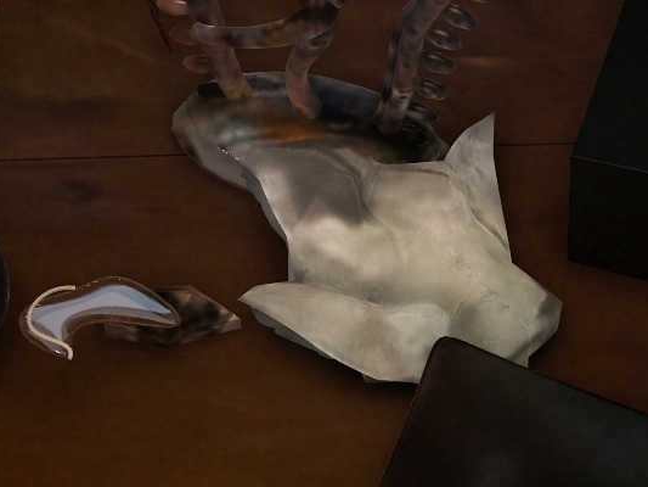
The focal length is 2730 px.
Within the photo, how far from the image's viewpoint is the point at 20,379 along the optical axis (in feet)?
3.288

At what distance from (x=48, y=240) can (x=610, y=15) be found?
0.797 ft

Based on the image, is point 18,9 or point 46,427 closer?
point 46,427

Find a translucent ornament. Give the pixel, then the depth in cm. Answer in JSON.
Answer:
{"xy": [170, 319], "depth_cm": 98.8}

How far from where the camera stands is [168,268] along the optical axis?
1.028m

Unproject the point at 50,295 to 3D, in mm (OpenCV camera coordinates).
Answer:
(-103, 19, 1024)

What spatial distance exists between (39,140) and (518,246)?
19.4 cm

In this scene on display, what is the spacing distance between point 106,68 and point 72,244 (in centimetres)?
8.7

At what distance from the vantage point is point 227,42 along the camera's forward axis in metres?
0.975

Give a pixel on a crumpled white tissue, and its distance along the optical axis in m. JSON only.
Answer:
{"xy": [420, 229], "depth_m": 0.993}

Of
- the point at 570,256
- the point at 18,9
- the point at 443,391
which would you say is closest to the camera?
the point at 443,391

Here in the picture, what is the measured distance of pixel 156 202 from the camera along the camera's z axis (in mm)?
1047

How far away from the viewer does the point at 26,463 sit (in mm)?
981

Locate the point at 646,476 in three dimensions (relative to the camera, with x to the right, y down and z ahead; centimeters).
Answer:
(11.2, 8.1, 94.9)

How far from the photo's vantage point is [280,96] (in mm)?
1041

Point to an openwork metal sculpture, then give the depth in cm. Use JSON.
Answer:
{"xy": [358, 124], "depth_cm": 103.1}

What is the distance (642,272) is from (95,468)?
0.214 m

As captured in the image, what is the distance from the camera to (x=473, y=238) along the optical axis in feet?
3.293

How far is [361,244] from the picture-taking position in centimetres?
99.0
